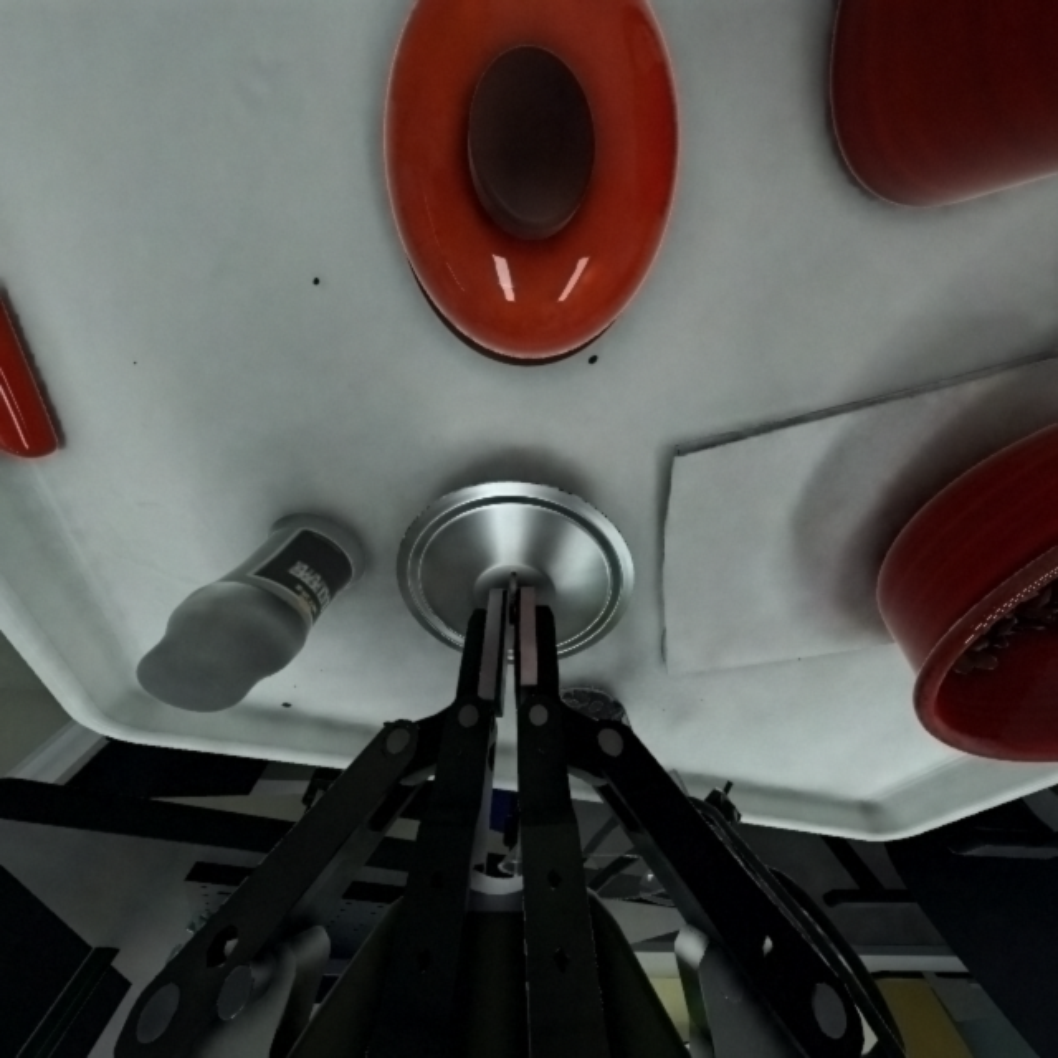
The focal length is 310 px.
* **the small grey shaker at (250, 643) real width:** 3.6 centimetres
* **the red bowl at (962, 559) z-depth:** 10.6 centimetres
